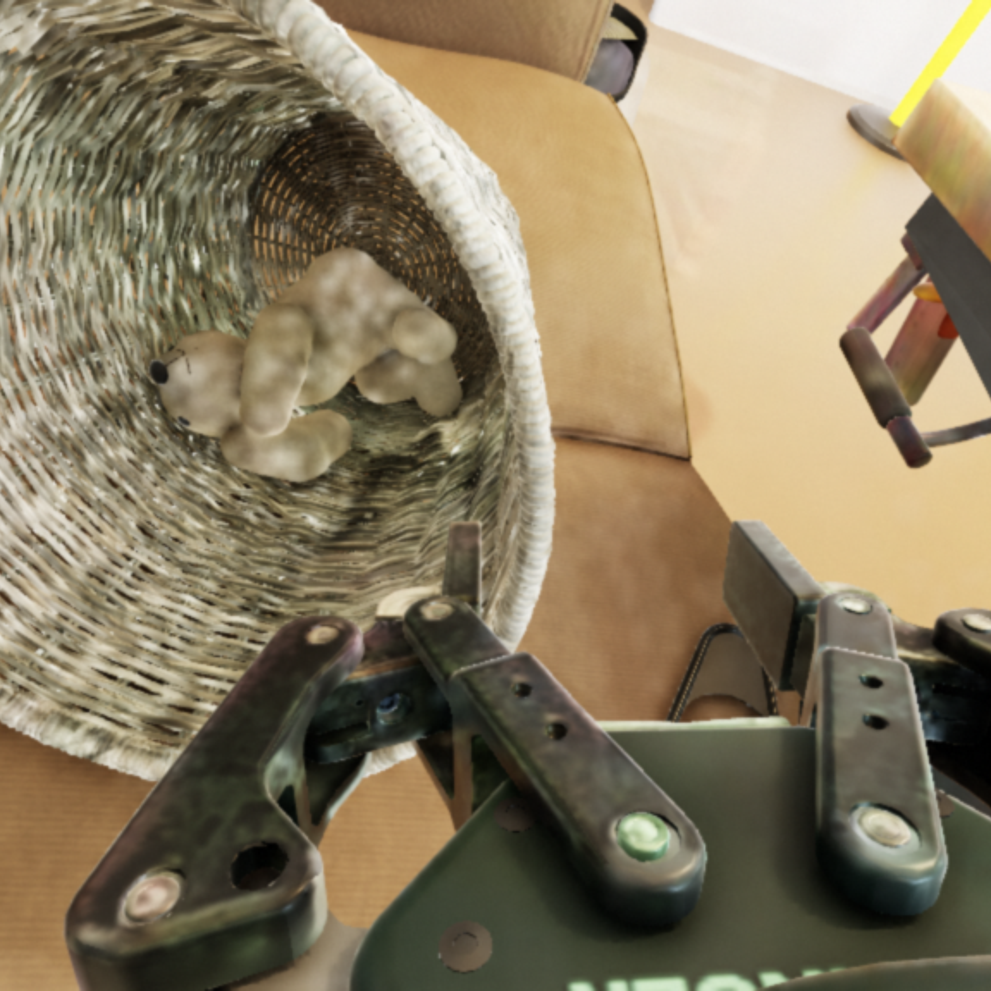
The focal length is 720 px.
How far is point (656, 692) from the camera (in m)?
0.391
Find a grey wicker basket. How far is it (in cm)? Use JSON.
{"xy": [110, 55], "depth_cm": 26.0}
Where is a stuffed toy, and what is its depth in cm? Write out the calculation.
Pixel: (210, 369)
Endpoints: (215, 436), (428, 308)
Apparent size = sqrt((428 - 215)^2 + (436 - 308)^2) = 249 px
Real size ≈ 13.3 cm
Distance from the camera = focal length * real size / apparent size = 720 * 13.3 / 249 = 38.5 cm
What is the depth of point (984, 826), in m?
0.083
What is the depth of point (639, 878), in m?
0.069
